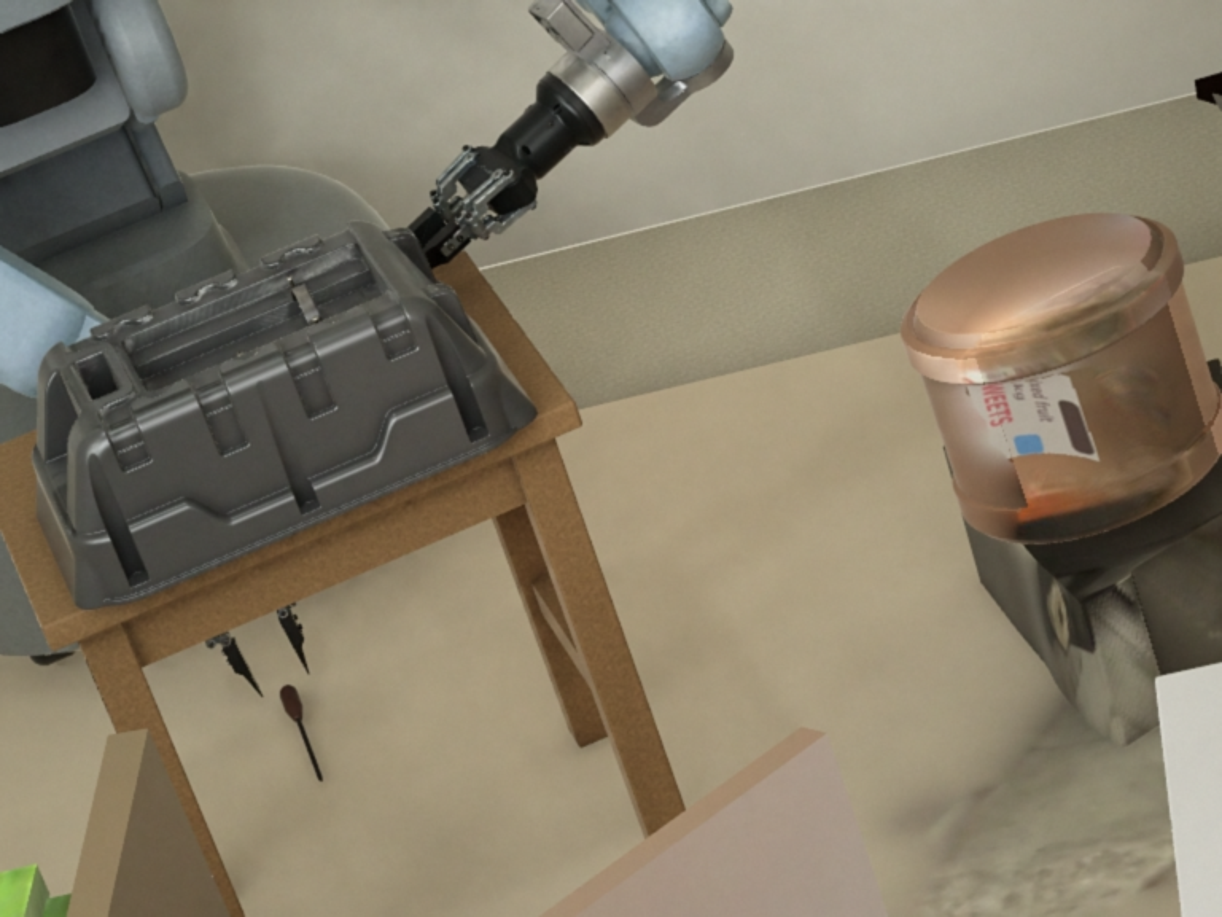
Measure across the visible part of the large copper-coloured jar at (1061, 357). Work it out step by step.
True size ≈ 26.2 cm
Edge pixels: (1019, 229), (1118, 526)
Apparent size = √((1118 − 1019)² + (526 − 229)²) = 313 px
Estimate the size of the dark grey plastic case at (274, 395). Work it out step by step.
True size ≈ 36.0 cm
Edge pixels: (36, 497), (467, 314)
Apparent size = √((467 − 36)² + (497 − 314)²) = 468 px
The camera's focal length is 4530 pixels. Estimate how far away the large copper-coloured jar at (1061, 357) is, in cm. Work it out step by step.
Distance = focal length × true size / apparent size = 4530 × 26.2 / 313 = 379.2 cm
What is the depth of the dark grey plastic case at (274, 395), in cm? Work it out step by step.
Distance = focal length × true size / apparent size = 4530 × 36.0 / 468 = 348.5 cm
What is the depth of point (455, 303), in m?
3.421
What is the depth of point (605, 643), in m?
3.577
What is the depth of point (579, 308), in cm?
460.6
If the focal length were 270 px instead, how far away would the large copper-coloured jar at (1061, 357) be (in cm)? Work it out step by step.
Distance = focal length × true size / apparent size = 270 × 26.2 / 313 = 22.6 cm
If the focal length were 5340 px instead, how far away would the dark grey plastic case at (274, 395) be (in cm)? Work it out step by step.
Distance = focal length × true size / apparent size = 5340 × 36.0 / 468 = 410.8 cm
